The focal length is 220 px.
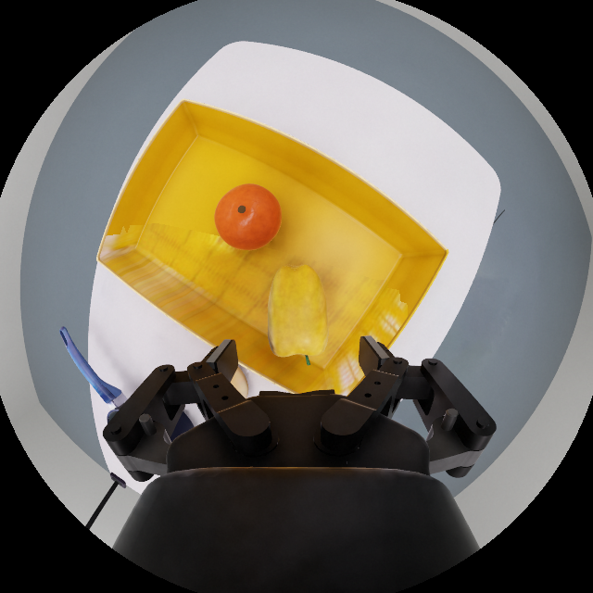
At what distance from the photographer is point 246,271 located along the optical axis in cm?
26.7

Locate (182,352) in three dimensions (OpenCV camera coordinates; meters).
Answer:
(-0.175, 0.086, 0.293)

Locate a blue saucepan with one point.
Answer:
(115,399)

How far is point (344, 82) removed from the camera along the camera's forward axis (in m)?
0.211

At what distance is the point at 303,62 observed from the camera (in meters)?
0.202

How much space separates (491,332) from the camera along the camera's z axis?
1.085 m

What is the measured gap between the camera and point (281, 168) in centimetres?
23.5

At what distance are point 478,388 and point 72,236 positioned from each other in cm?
339.9

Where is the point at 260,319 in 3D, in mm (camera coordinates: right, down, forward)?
(-47, 30, 279)

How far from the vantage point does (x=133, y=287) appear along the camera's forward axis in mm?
221

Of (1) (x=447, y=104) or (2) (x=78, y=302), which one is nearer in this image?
(1) (x=447, y=104)

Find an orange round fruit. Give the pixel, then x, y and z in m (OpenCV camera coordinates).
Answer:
(261,212), at (-0.033, -0.079, 0.191)

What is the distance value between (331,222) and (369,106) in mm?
208

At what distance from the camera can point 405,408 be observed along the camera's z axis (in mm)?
1182

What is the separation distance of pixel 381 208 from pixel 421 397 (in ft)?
0.660

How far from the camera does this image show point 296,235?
0.258m

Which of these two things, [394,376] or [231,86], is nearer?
[394,376]

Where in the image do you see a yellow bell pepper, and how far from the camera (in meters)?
[298,314], 0.210 meters

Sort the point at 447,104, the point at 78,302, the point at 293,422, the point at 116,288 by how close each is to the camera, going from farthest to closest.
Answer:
1. the point at 78,302
2. the point at 447,104
3. the point at 116,288
4. the point at 293,422

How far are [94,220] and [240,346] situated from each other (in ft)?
5.252
